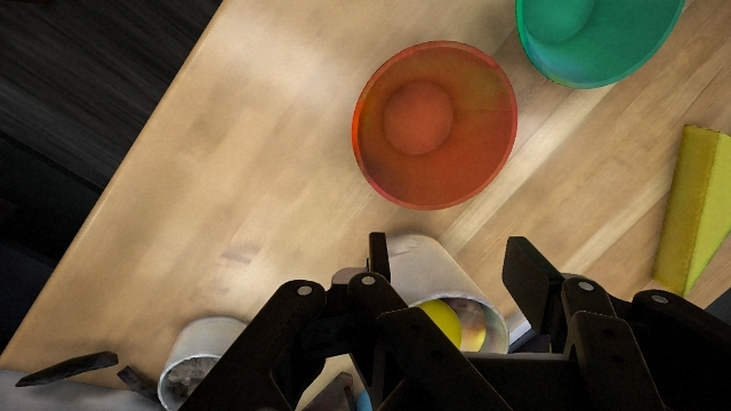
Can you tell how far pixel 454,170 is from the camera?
Roughly 319 millimeters
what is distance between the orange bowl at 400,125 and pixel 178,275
Roughly 242 millimeters
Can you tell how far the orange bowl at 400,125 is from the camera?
Roughly 329 millimeters
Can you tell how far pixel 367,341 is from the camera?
Roughly 117 millimeters
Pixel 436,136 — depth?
Roughly 337 millimeters
